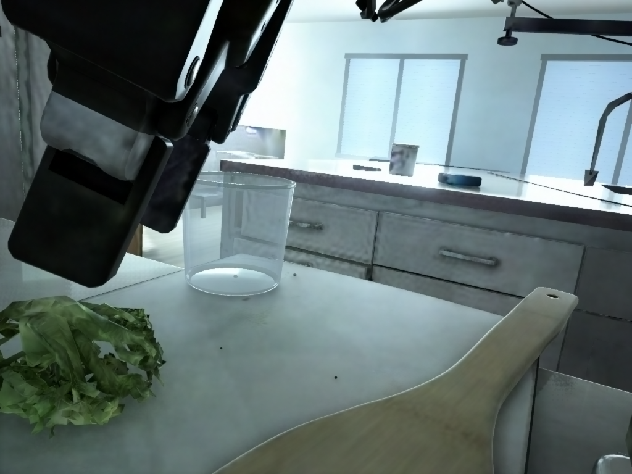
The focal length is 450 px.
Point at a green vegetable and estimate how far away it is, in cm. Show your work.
Location: (44, 336)
Endpoints: (83, 301), (83, 424)
Apparent size = 424 - 301 = 123 px
Actual size ≈ 3.6 cm
Distance = focal length · actual size / apparent size = 450 · 3.6 / 123 = 13.2 cm
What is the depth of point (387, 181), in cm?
123.4
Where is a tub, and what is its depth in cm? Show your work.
Location: (399, 166)
Endpoints: (390, 158), (415, 160)
Apparent size = √((415 - 390)² + (160 - 158)²) = 25 px
Actual size ≈ 8.7 cm
Distance = focal length · actual size / apparent size = 450 · 8.7 / 25 = 156.6 cm
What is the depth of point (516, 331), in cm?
22.6
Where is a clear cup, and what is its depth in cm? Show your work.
Location: (252, 246)
Endpoints: (182, 225), (285, 242)
Apparent size = √((285 - 182)² + (242 - 225)²) = 104 px
Actual size ≈ 6.0 cm
Distance = focal length · actual size / apparent size = 450 · 6.0 / 104 = 26.0 cm
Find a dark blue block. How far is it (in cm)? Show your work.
Location: (471, 178)
Endpoints: (438, 177), (481, 181)
Apparent size = √((481 - 438)² + (181 - 177)²) = 43 px
Actual size ≈ 12.7 cm
Distance = focal length · actual size / apparent size = 450 · 12.7 / 43 = 132.9 cm
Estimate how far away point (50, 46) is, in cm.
7.2
